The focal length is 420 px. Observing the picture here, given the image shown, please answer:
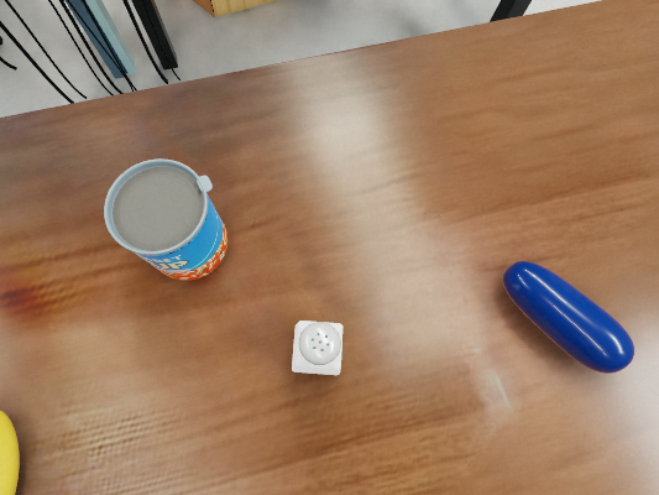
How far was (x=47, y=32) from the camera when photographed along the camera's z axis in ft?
4.228

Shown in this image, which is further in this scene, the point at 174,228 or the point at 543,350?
the point at 543,350

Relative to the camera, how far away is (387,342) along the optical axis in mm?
338

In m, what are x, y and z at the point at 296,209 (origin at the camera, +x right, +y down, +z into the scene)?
(-0.029, -0.033, 0.366)

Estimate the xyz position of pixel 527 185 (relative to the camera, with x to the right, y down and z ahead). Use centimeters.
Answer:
(17.5, -5.5, 38.5)

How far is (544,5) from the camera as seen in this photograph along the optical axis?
1411 mm

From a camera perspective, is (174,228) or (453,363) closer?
(174,228)

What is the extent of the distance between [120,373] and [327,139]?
0.859 feet

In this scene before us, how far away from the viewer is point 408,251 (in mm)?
361

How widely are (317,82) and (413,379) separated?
281 millimetres

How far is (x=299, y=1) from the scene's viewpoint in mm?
1370

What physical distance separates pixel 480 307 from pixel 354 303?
4.03 inches

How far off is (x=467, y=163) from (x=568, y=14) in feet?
0.679

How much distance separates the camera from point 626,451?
0.326 meters

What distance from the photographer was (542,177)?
388mm

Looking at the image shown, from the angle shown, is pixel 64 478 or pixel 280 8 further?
pixel 280 8

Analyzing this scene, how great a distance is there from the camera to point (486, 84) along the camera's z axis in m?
0.413
